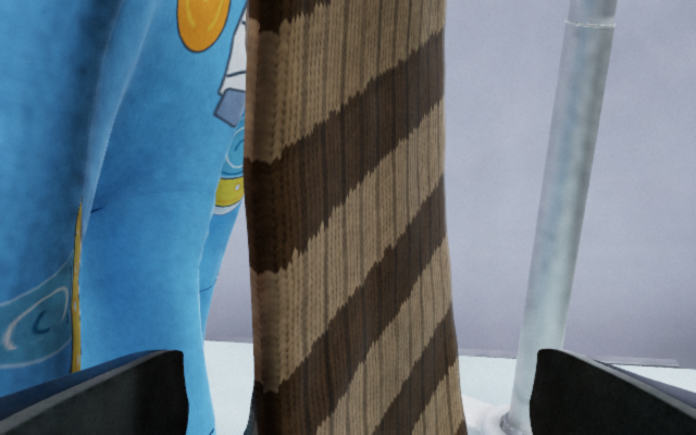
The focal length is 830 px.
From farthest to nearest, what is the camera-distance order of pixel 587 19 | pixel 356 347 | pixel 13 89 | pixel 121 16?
pixel 587 19, pixel 121 16, pixel 13 89, pixel 356 347

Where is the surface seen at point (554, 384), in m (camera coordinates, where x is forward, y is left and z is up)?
(0.101, -0.025, -0.021)

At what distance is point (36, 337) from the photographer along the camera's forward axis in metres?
0.15

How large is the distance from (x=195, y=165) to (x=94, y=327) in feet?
0.17

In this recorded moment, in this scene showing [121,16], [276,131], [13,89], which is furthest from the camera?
[121,16]

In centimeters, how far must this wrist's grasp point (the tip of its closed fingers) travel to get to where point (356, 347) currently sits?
0.2

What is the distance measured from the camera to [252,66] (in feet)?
0.24

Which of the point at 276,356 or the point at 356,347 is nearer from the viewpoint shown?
the point at 276,356

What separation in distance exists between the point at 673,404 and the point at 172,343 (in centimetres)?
19.1

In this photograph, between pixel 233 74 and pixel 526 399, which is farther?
pixel 526 399

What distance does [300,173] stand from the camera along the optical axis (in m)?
0.08

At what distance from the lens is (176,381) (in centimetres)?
10.5

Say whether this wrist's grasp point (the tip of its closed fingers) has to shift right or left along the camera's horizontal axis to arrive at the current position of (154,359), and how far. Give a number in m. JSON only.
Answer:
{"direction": "left", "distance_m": 0.024}

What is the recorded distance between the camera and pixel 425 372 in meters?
0.14

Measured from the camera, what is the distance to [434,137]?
132mm

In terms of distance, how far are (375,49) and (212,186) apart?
15.0 cm

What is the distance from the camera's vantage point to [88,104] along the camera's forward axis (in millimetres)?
137

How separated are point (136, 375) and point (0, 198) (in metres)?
0.06

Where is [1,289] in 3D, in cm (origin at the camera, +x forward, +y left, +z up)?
(14.0, 5.9, -1.2)

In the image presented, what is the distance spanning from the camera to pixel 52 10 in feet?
0.40

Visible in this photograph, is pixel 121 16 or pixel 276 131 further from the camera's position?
pixel 121 16

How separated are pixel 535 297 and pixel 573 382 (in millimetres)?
361

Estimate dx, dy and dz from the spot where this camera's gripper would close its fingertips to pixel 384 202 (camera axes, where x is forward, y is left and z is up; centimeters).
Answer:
(0.6, -0.3, 1.8)

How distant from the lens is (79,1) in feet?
0.41

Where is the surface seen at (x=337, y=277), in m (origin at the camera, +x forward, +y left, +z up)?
(0.096, 0.001, -0.007)

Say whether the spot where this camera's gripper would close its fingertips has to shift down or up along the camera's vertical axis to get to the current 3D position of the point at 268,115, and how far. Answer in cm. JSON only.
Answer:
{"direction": "up", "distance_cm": 2.5}

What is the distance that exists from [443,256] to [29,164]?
70 millimetres
